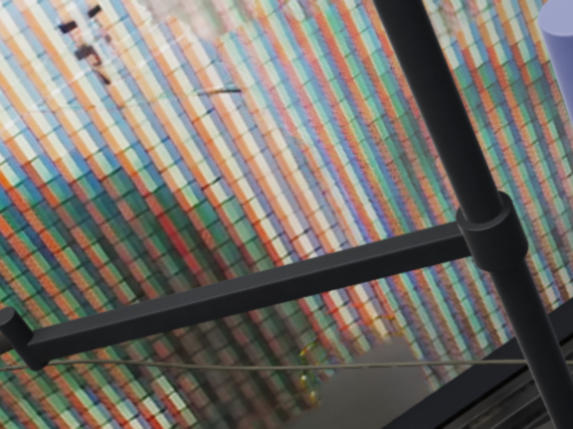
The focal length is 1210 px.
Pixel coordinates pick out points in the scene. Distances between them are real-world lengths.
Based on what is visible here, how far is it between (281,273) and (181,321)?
10.7 cm

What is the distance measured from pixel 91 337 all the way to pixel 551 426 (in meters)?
0.51

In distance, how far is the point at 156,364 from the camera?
4.150ft

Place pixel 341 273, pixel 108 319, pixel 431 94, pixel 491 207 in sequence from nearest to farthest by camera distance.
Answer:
pixel 431 94
pixel 491 207
pixel 341 273
pixel 108 319

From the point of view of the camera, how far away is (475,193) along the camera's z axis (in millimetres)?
959

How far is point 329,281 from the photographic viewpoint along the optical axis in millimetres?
1043

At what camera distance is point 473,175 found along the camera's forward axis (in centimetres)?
94.8

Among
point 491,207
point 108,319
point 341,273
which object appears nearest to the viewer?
point 491,207

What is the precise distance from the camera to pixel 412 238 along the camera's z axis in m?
1.02

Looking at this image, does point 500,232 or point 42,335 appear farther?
point 42,335

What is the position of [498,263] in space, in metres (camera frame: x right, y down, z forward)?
(0.174, 0.040, 0.996)

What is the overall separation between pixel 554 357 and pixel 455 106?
0.29m

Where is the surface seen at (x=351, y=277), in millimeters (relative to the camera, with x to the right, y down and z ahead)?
(56, 54, 1038)

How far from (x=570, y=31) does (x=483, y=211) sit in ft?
1.80

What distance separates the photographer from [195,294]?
3.542ft

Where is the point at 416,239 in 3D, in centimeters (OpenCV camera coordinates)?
(10.9, 2.1, 101.4)

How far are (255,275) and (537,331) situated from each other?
0.824ft

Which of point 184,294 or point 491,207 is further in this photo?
point 184,294

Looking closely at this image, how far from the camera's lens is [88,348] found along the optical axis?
1122mm

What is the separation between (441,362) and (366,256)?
0.928 feet

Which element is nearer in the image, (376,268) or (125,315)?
(376,268)

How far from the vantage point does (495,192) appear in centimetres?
97.1

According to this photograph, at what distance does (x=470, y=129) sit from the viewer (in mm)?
931
